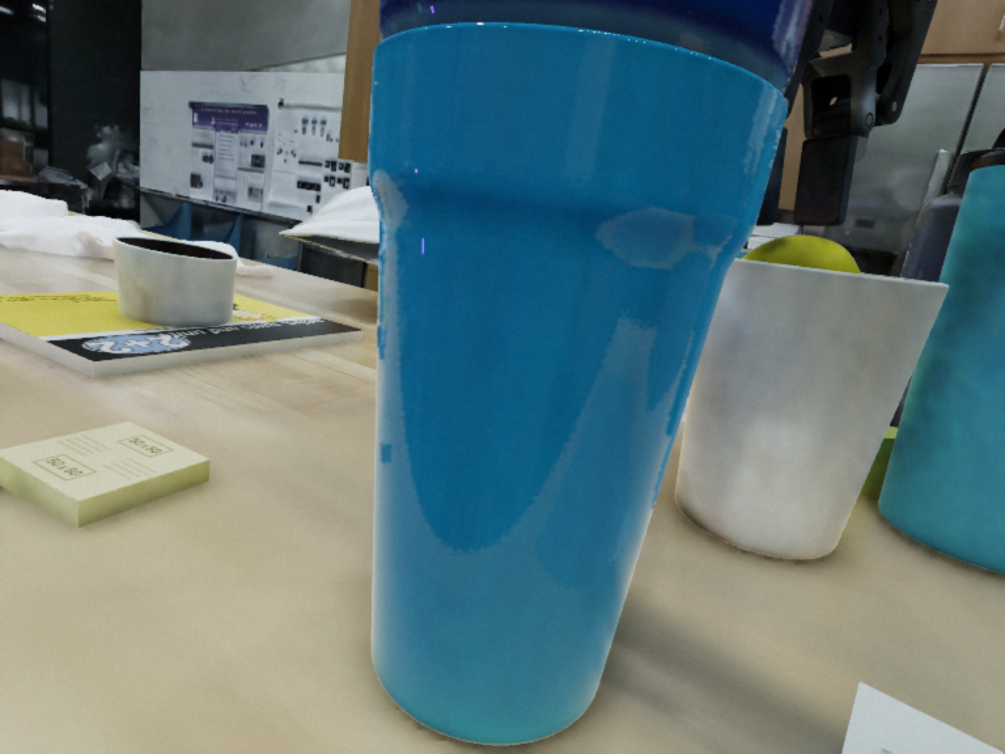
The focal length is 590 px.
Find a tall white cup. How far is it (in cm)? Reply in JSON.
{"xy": [783, 389], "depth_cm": 22.6}
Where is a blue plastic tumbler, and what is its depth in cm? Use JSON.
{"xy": [518, 299], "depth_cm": 10.4}
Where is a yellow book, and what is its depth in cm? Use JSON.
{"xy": [121, 348], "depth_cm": 36.7}
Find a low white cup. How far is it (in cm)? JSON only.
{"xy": [177, 271], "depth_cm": 42.3}
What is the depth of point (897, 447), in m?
0.299
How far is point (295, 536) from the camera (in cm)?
21.2
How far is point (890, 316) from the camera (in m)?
0.213
